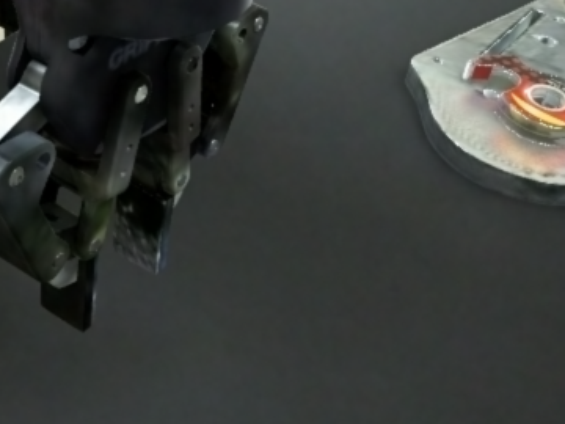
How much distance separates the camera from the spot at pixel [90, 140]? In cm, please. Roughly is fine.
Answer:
28
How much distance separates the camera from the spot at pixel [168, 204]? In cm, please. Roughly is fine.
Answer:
35
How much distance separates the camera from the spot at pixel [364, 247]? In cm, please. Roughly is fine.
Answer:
57
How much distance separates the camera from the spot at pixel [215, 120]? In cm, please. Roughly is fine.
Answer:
34
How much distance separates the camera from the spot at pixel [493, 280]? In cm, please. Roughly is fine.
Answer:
57
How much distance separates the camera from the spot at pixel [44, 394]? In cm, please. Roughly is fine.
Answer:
46
